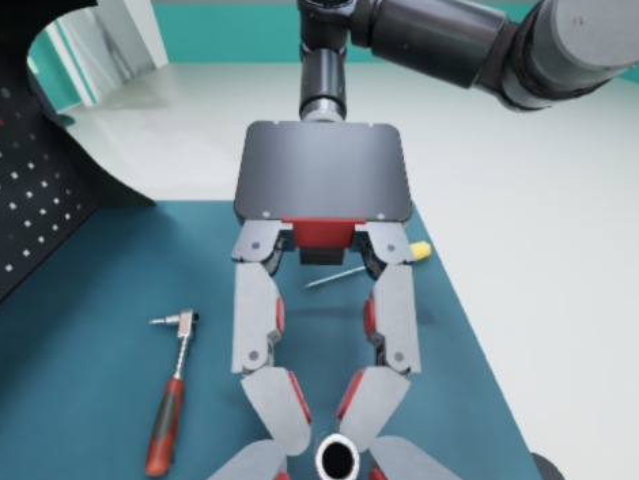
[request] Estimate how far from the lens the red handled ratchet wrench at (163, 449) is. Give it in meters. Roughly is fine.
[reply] 0.29
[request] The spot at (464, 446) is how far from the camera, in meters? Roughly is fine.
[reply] 0.31
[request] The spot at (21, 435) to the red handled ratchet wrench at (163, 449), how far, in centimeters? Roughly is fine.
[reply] 18
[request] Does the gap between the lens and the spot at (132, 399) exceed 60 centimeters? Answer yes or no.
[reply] No.
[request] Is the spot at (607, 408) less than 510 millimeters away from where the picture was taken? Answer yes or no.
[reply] No.
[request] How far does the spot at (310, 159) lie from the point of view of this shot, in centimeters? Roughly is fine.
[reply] 25
